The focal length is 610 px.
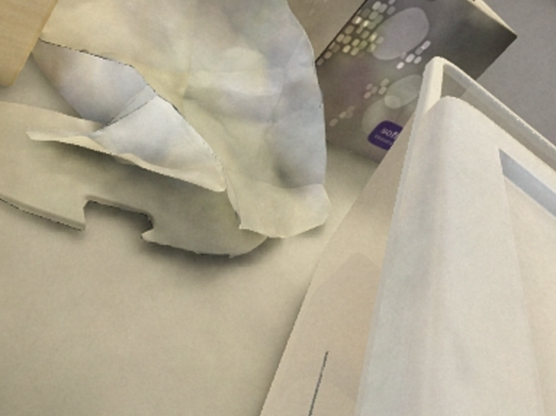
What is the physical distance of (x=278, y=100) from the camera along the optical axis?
0.330 metres

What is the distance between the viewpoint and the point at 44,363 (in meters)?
0.194

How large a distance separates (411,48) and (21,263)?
0.276m

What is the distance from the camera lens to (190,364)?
0.228 metres

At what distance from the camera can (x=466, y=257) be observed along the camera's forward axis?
117mm

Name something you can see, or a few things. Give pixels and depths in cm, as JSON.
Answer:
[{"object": "white crumpled tissue paper", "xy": [198, 0], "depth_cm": 33.3}]

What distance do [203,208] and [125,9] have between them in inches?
4.93

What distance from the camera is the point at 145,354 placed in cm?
21.9

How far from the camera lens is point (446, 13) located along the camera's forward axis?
0.375 meters

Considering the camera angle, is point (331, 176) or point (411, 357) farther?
point (331, 176)

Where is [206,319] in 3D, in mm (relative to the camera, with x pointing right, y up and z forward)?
(-28, -43, 248)

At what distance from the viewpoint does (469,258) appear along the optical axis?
0.387ft

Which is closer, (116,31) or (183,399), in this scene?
(183,399)

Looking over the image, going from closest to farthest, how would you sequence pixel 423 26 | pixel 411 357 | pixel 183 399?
pixel 411 357 < pixel 183 399 < pixel 423 26

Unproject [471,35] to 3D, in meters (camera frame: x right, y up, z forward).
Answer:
(0.126, 0.113, 0.392)

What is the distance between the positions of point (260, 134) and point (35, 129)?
124 mm

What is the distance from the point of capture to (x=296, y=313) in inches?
11.19

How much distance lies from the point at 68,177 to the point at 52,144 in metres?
0.018
